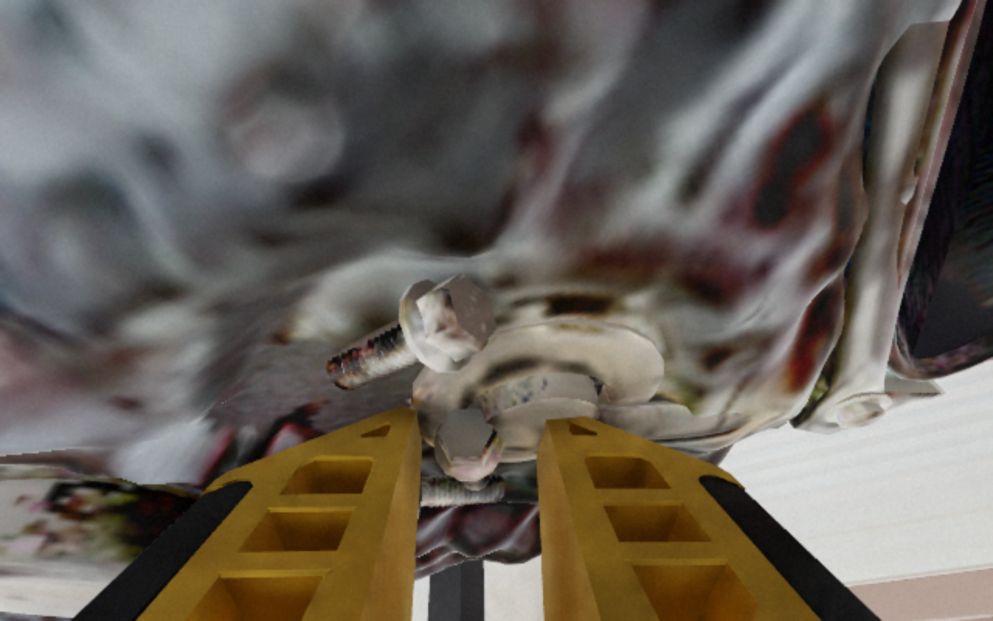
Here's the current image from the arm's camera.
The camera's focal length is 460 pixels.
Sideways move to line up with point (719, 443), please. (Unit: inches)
2.3 in to the right
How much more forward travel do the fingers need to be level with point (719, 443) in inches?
0.3 in
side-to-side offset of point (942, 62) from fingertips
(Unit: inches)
2.7 in to the right
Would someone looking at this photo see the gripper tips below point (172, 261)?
yes
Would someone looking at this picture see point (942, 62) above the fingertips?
yes
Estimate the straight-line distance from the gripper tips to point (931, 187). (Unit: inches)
3.7 in
